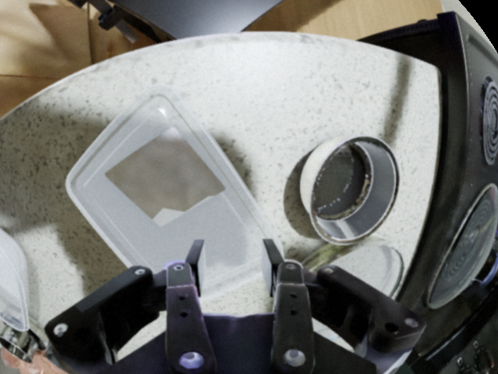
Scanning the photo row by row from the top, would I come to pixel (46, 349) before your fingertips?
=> no
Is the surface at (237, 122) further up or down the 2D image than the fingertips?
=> up
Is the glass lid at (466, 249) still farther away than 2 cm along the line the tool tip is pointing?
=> yes
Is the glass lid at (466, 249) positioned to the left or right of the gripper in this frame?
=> right
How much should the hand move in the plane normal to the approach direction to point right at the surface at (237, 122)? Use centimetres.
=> 0.6 cm right, then 9.5 cm up
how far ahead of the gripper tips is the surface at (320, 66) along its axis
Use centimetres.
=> about 5.6 cm
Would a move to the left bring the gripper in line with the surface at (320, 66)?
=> no
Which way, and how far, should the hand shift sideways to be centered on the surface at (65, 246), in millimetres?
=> 206 mm left
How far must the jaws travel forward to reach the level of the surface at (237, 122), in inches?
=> about 2.4 in
